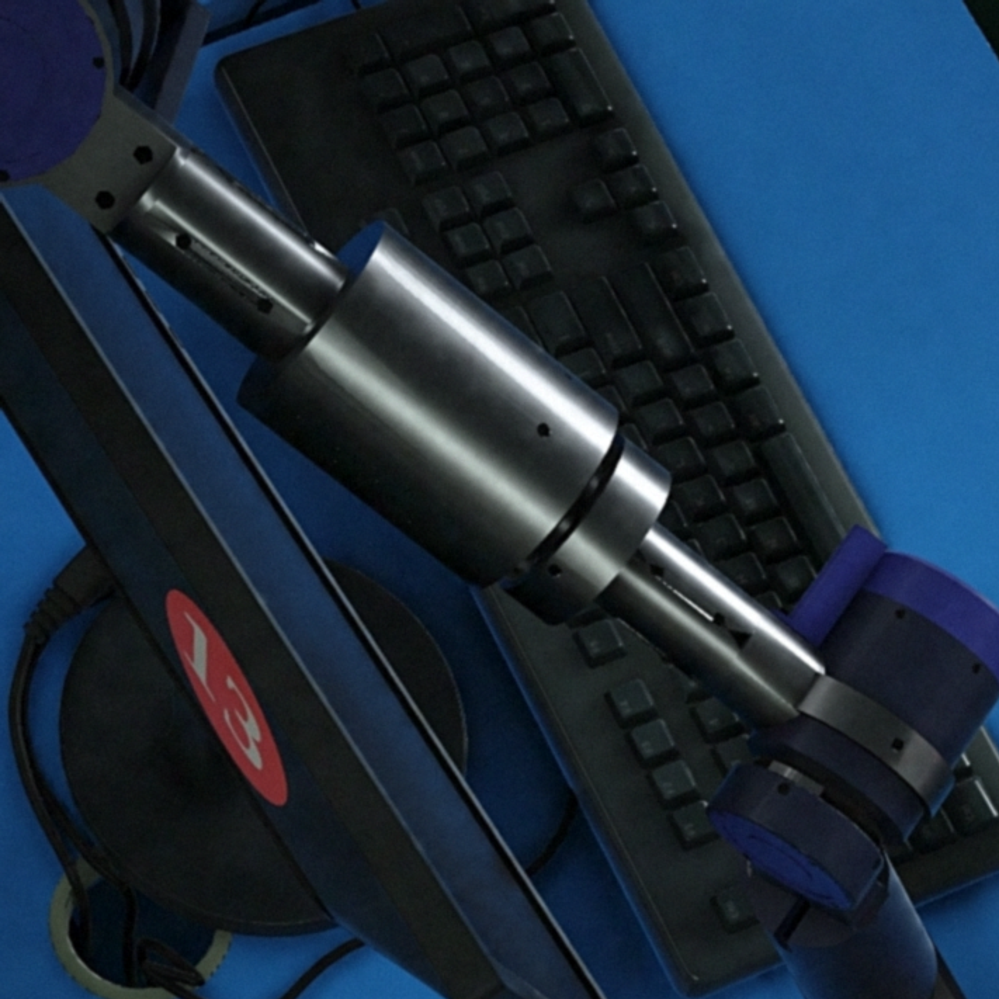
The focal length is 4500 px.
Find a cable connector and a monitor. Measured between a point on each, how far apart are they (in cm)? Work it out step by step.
Cable connector: pixel (92, 582), depth ≈ 178.5 cm
Monitor: pixel (212, 758), depth ≈ 172.6 cm
Gap across the image ≈ 8.8 cm
Depth gap = 178.5 - 172.6 = 5.9 cm
Distance = √(gap across the image² + depth gap²) = √(8.8² + 5.9²) = 10.6 cm
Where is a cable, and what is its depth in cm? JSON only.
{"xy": [158, 975], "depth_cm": 173.7}
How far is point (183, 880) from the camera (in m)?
1.745
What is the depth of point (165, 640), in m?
1.523
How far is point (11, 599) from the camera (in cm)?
180.2
